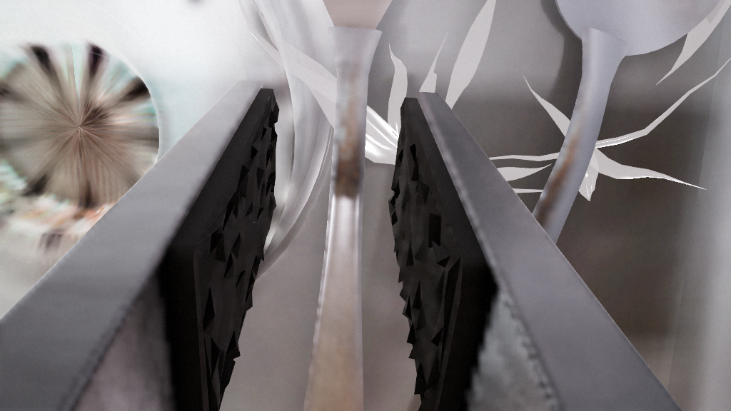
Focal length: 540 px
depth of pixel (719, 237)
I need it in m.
0.124 metres
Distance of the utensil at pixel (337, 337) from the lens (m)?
0.112 metres
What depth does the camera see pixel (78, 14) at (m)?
0.109 metres
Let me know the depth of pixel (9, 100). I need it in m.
0.126 metres
